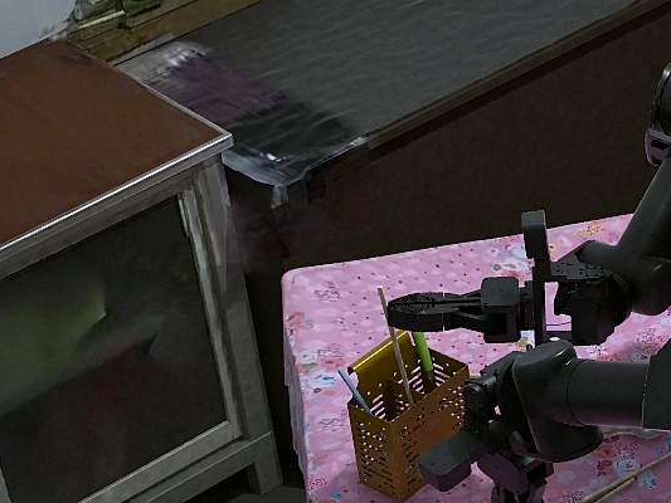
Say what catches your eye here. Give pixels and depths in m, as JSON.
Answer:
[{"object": "chopstick", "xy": [589, 497], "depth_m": 2.567}]

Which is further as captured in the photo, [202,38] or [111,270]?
[202,38]

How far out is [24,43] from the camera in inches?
151.92

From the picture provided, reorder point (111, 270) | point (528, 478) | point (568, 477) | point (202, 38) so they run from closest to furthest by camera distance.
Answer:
point (528, 478)
point (568, 477)
point (111, 270)
point (202, 38)

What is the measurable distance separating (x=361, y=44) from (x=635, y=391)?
5.920 feet

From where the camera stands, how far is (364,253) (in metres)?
3.675

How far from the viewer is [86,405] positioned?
139.68 inches

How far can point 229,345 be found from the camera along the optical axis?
144.72 inches

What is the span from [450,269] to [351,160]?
55.8 centimetres

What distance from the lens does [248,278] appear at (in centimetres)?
370.6

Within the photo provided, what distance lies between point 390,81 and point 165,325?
609 millimetres

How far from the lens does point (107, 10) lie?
3.904m

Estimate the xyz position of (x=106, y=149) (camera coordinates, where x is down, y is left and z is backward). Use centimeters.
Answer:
(-17.6, 39.3, -349.3)

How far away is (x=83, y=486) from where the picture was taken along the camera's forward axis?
11.844 ft

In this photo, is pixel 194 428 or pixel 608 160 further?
pixel 608 160

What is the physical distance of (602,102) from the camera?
3.920m

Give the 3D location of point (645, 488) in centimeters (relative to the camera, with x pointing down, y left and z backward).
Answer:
(30.1, -39.3, -257.7)

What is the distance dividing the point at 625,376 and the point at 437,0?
1.901 meters
